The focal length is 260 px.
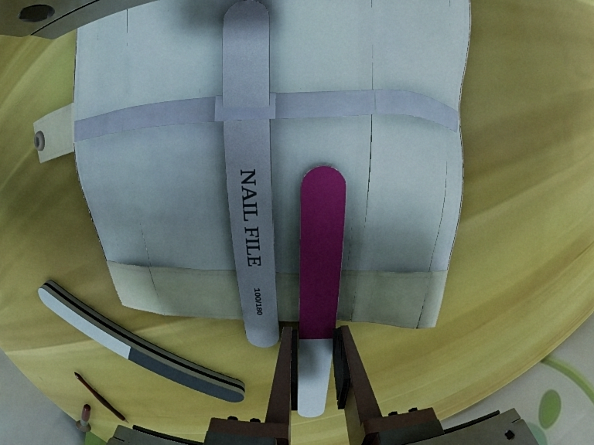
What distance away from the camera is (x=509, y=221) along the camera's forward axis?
134mm

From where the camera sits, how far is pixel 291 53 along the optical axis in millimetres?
93

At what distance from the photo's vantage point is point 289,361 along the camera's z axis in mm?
104

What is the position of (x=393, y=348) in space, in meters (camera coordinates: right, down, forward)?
(0.071, 0.092, 0.168)

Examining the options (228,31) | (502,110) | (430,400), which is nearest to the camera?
(228,31)

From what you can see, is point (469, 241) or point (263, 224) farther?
point (469, 241)

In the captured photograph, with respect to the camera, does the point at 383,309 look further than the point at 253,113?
Yes

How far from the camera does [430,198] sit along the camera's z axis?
109 millimetres

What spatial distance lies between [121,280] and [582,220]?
14.99 inches

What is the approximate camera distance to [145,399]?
19.0 cm

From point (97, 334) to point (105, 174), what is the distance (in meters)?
0.12

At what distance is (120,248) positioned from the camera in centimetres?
12.1

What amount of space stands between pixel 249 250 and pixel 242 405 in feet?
0.55

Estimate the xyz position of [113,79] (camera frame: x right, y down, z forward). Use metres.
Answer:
(-0.087, -0.068, 0.089)

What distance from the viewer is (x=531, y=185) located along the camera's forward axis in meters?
0.12

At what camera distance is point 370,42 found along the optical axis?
90 millimetres

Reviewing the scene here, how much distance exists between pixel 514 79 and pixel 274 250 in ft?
0.56

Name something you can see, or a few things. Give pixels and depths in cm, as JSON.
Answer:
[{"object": "red handled powder brush", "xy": [87, 412], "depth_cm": 20.0}, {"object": "light grey nail file", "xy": [242, 154], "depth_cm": 10.3}]
